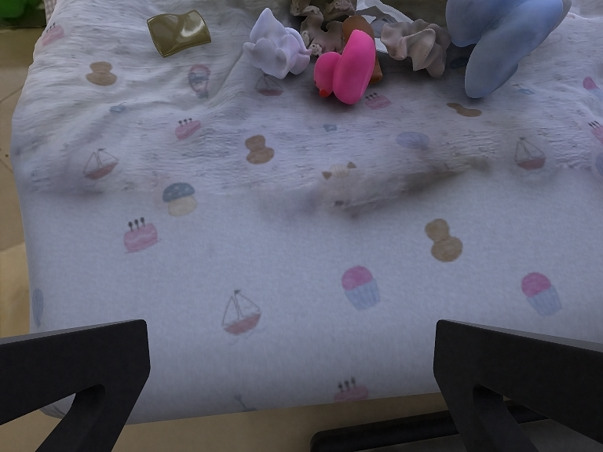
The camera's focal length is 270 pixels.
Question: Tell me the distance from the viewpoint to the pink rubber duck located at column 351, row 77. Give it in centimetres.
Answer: 20.2 centimetres, roughly.

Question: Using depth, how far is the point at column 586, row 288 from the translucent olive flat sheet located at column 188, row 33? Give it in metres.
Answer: Estimated: 0.349 metres.

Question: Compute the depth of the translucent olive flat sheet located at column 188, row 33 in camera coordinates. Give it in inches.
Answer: It's roughly 9.3 inches from the lens.

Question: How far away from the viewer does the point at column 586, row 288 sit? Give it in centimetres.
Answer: The camera is 16.7 centimetres from the point at column 586, row 288.

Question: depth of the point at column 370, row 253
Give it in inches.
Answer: Roughly 6.7 inches.

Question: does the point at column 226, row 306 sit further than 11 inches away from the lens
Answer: no

